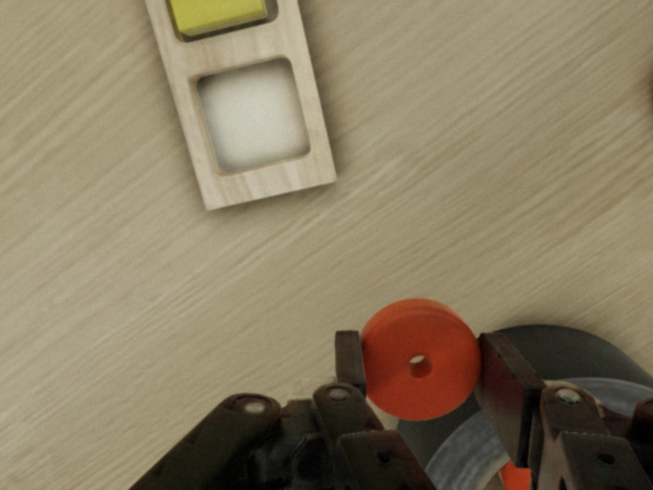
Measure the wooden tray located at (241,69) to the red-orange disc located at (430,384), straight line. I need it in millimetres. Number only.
138
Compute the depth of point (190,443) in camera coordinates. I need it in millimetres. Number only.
104
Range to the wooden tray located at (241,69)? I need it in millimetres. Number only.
217
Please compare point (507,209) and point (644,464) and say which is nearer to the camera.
point (644,464)
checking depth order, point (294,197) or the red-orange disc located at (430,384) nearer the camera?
red-orange disc located at (430,384)
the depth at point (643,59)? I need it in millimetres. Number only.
221
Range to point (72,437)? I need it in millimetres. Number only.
261
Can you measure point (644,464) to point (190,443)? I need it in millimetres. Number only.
93
